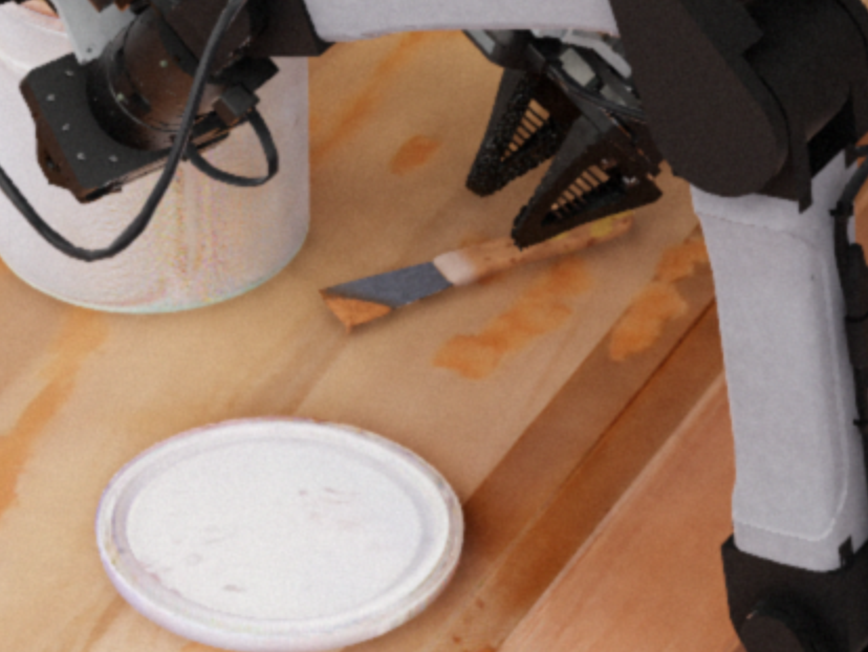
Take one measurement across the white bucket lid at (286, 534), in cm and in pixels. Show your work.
True size ≈ 18.4 cm
Edge pixels: (96, 534), (463, 534)
Apparent size = 463 - 96 = 367 px
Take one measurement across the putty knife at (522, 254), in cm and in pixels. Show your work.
True size ≈ 17.8 cm
Edge pixels: (331, 310), (632, 223)
Apparent size = sqrt((632 - 331)^2 + (310 - 223)^2) = 313 px
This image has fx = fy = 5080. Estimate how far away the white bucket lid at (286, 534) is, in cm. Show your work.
Depth = focal length * true size / apparent size = 5080 * 18.4 / 367 = 254.7 cm
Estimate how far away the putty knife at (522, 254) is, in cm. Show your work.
Depth = focal length * true size / apparent size = 5080 * 17.8 / 313 = 288.9 cm
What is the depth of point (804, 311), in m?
2.191
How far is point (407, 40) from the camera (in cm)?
294.2
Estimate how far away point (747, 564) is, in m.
2.273
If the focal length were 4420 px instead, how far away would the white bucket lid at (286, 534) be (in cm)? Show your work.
Depth = focal length * true size / apparent size = 4420 * 18.4 / 367 = 221.6 cm
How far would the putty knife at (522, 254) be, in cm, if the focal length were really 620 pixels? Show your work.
Depth = focal length * true size / apparent size = 620 * 17.8 / 313 = 35.3 cm
